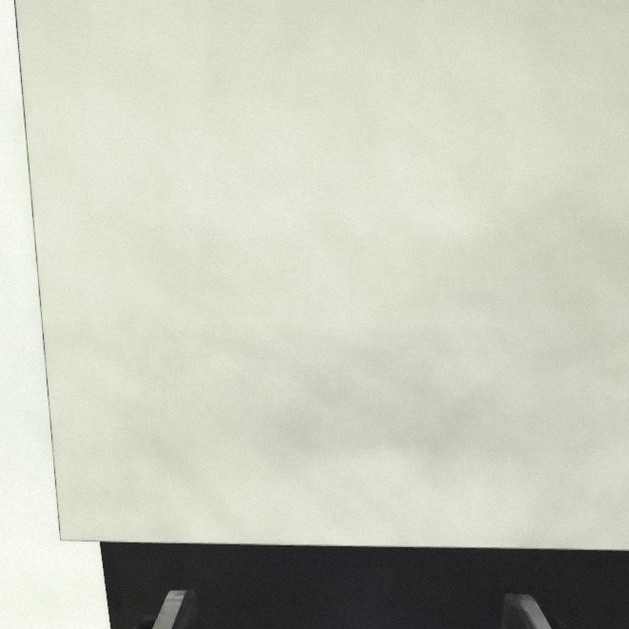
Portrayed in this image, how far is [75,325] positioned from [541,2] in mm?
135

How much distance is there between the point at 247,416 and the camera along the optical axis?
0.106 meters

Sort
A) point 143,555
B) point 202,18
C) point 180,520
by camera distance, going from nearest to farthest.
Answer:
point 202,18, point 180,520, point 143,555

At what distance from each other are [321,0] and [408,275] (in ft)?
0.217

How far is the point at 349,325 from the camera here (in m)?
0.101

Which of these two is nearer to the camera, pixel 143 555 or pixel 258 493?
pixel 258 493

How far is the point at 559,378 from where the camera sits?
0.330 feet

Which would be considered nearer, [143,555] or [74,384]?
[74,384]

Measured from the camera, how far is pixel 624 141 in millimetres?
91

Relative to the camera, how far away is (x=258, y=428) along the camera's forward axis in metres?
0.106

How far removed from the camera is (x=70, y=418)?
10.8cm

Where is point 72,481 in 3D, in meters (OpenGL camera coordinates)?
(-0.065, -0.045, -0.111)

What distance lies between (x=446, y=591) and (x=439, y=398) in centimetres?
15.3

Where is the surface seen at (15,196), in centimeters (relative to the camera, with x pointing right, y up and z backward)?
(-12.8, 5.1, -17.5)

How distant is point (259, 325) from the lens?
0.102 m

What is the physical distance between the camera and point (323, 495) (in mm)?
109

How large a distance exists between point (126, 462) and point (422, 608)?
17.4 centimetres

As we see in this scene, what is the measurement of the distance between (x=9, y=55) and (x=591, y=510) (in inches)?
10.30

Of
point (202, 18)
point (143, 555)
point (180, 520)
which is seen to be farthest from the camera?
point (143, 555)

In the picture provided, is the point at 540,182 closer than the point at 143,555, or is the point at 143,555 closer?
the point at 540,182

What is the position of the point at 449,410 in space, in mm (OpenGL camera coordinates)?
(35, -25, -103)

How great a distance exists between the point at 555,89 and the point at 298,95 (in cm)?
6.0

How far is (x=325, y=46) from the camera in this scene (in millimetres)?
90
